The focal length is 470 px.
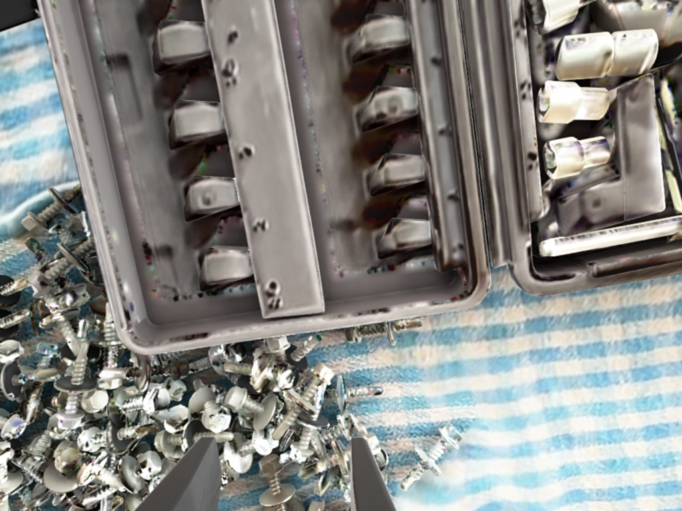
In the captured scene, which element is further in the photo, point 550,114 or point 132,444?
point 132,444

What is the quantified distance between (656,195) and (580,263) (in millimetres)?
31

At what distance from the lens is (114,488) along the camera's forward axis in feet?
0.562

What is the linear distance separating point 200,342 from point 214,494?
61 millimetres

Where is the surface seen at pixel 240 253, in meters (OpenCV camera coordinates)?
(-0.033, -0.001, 0.154)

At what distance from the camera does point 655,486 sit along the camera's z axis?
193 millimetres

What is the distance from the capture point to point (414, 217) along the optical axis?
0.533 feet

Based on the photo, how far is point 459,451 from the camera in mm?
192

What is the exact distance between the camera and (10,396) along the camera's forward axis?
0.555 feet

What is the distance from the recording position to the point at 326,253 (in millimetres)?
163

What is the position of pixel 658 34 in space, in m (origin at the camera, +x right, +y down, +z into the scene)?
(0.099, -0.069, 0.145)

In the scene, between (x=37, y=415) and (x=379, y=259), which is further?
(x=37, y=415)

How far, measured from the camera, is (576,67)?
0.143 m

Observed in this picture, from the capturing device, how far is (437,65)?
148mm

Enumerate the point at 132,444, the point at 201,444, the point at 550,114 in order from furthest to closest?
1. the point at 132,444
2. the point at 550,114
3. the point at 201,444

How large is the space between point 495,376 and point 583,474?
0.058 meters

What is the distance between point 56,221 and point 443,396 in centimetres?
16.3
